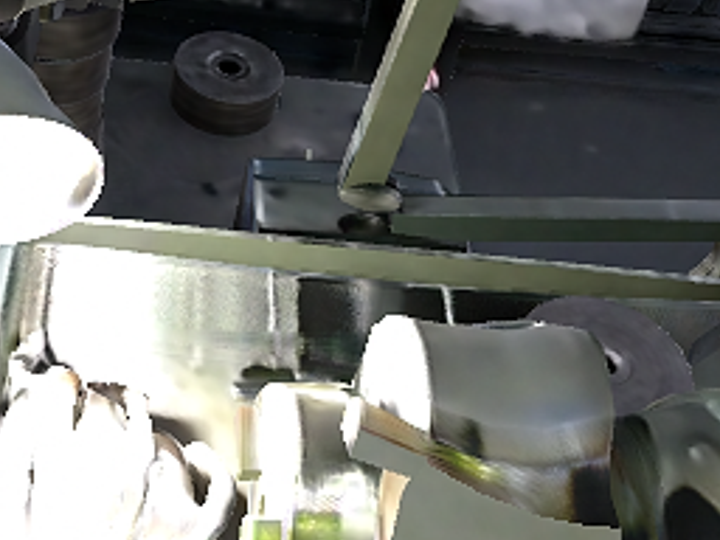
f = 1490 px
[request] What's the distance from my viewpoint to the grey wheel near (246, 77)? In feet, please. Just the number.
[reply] 4.3
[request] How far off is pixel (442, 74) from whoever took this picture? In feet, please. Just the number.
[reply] 7.6
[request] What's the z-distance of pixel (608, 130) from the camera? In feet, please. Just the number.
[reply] 7.8
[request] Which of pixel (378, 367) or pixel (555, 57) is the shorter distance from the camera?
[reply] pixel (378, 367)
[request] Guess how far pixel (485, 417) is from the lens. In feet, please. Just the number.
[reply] 1.9
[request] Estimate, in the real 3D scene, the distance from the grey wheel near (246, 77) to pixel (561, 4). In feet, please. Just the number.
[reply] 3.5
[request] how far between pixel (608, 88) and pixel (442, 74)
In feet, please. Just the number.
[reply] 1.0
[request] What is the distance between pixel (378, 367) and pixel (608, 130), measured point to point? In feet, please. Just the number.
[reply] 5.8
